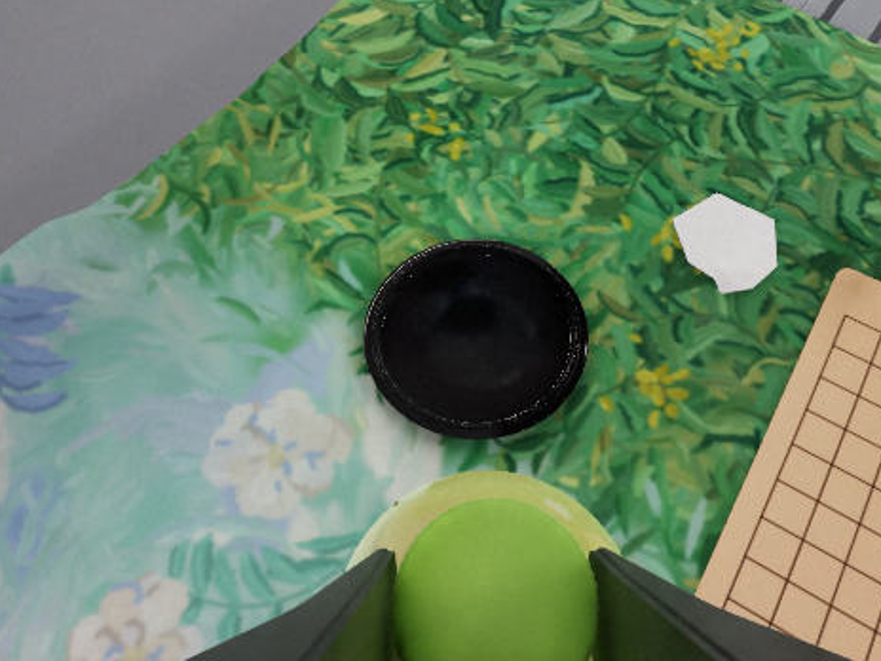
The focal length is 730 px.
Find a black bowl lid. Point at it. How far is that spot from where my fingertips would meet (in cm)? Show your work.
Where the fingertips would meet: pixel (484, 569), depth ≈ 11.7 cm
Black bowl lid: pixel (454, 316), depth ≈ 43.8 cm
Forward = object depth - fingertip depth = 43.8 - 11.7 = 32.1 cm
Right of the fingertips ≈ -0.8 cm
Down from the fingertips ≈ -4.2 cm
Distance = √(forward² + right² + down²) = √(32.1² + (-0.8)² + (-4.2)²) = 32.4 cm
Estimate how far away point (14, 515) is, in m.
0.379
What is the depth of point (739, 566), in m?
0.371
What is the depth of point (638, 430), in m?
0.408
